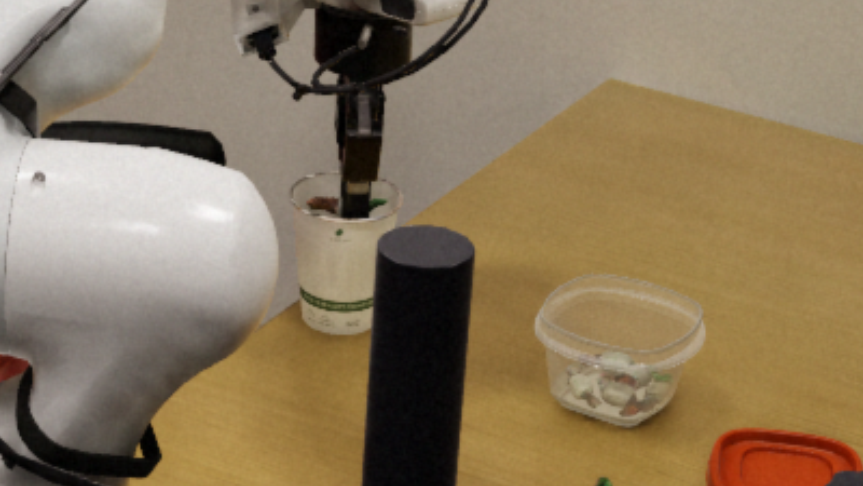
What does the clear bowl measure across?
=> 11 cm
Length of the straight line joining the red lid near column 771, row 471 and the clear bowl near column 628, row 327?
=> 18 cm
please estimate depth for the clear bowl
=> 211 cm
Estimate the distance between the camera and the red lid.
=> 199 cm
